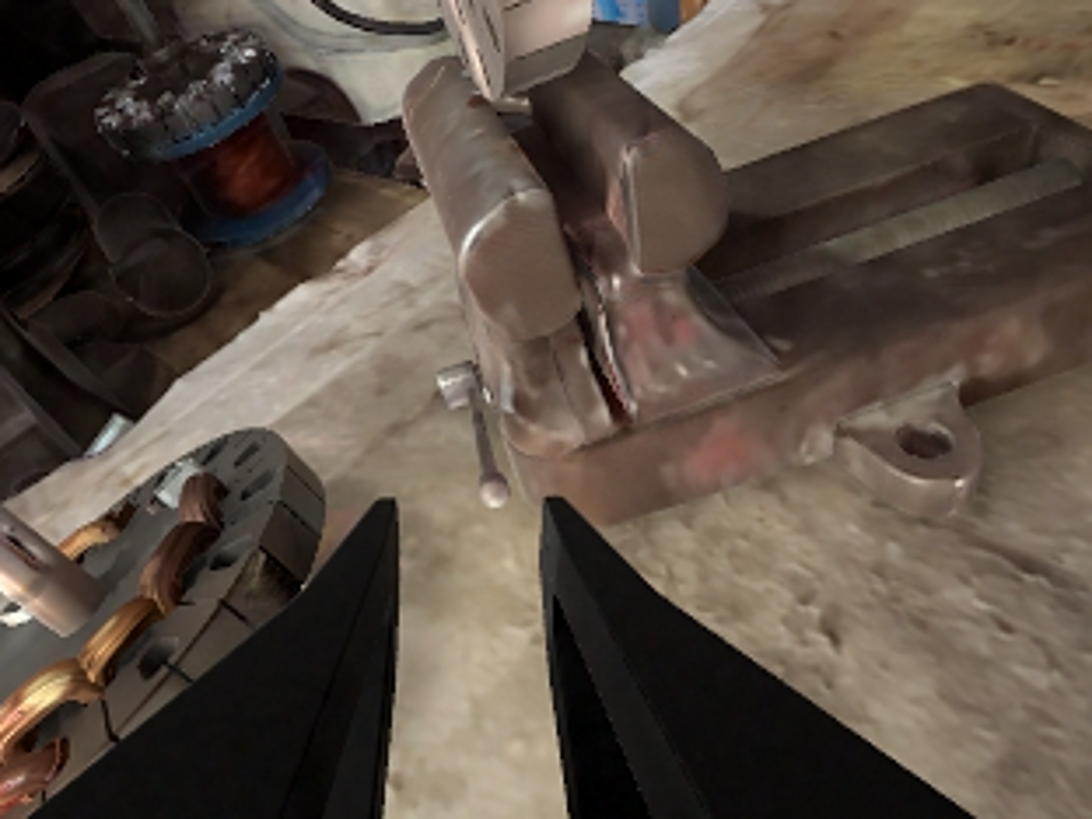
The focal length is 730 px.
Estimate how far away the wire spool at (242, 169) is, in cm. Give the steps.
True size: about 9.9 cm
Edges: (213, 126), (283, 227)
Size in the image = sqrt((283 - 213)^2 + (227 - 126)^2) = 123 px
Depth = focal length * true size / size in the image = 730 * 9.9 / 123 = 58.8 cm
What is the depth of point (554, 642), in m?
0.100
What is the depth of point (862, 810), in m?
0.047
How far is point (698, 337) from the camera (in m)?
0.213
